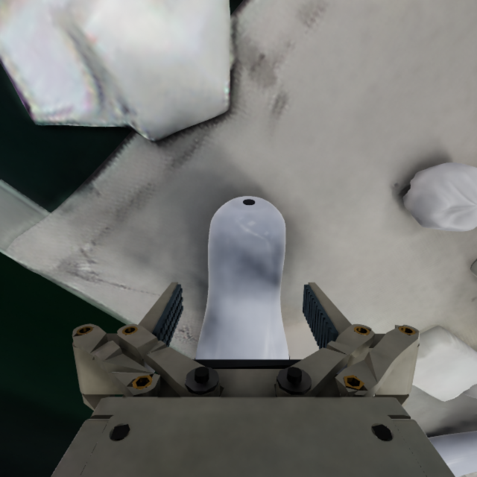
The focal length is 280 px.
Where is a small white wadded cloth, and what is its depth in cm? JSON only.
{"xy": [434, 199], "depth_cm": 14.9}
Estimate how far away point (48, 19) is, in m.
0.12
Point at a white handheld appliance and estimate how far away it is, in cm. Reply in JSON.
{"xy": [246, 285], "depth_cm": 15.5}
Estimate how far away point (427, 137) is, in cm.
16.3
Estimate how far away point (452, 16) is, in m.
0.13
